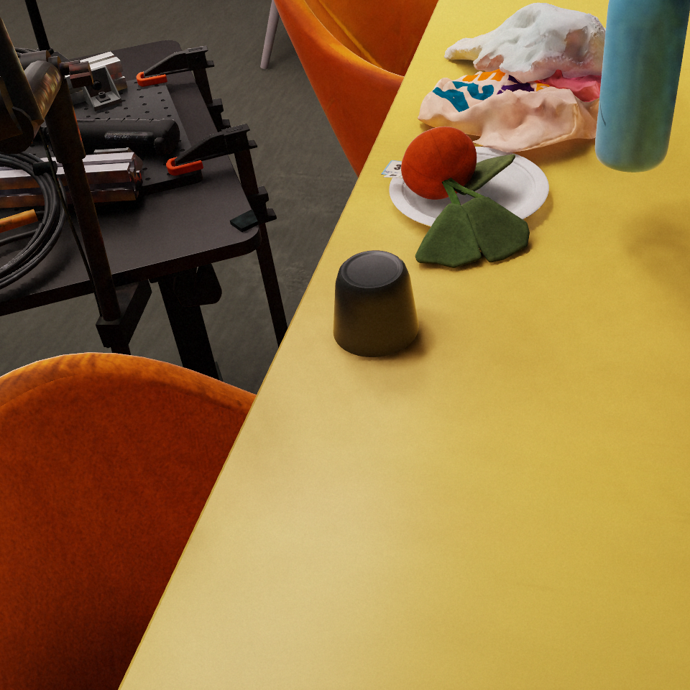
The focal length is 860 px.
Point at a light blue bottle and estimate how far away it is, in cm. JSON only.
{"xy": [649, 44], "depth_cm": 74.6}
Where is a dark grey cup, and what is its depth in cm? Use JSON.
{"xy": [364, 305], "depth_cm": 74.1}
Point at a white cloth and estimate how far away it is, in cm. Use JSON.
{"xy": [578, 42], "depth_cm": 101.3}
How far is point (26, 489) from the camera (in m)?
0.700
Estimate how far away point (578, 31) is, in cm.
100.4
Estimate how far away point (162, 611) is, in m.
0.594
